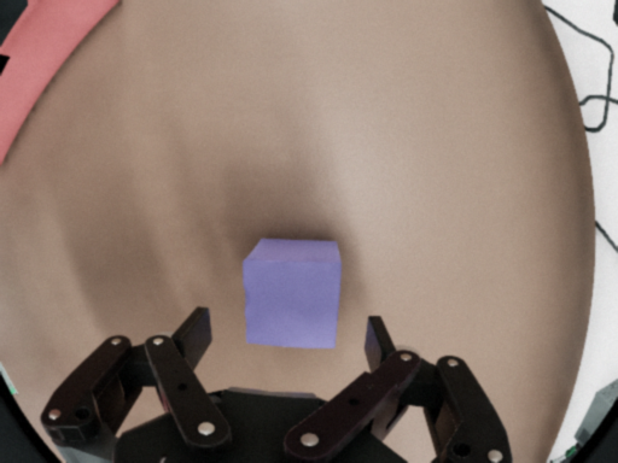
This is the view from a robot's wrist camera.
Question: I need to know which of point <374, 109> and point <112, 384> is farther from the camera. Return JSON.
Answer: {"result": "point <374, 109>"}

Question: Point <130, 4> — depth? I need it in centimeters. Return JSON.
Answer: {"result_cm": 19.3}

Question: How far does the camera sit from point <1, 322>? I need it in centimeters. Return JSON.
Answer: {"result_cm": 26.7}

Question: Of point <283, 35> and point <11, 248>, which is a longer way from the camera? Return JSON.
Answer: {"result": "point <11, 248>"}

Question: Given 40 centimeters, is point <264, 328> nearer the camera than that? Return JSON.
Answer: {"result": true}

